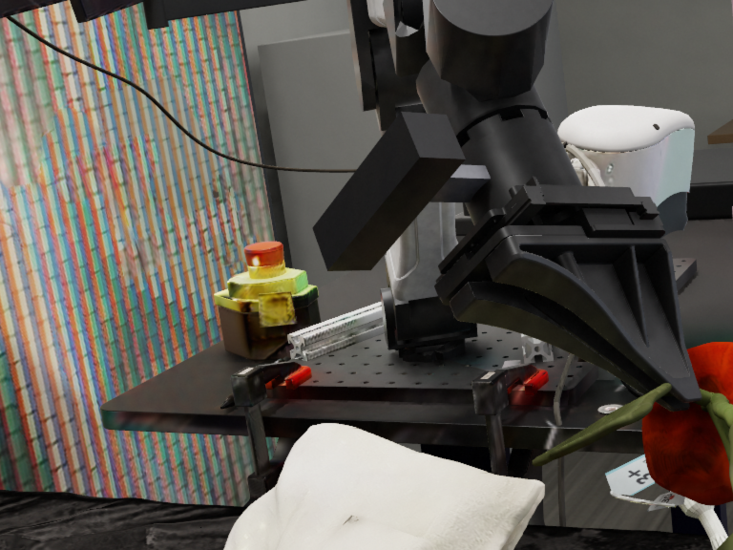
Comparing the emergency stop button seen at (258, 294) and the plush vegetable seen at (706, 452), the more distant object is the emergency stop button.
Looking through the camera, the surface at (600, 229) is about fifty-nine centimetres away.
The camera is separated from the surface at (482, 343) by one hundred seventeen centimetres.
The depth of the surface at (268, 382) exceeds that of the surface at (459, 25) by fifty-five centimetres.
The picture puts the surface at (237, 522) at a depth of eighty-three centimetres.
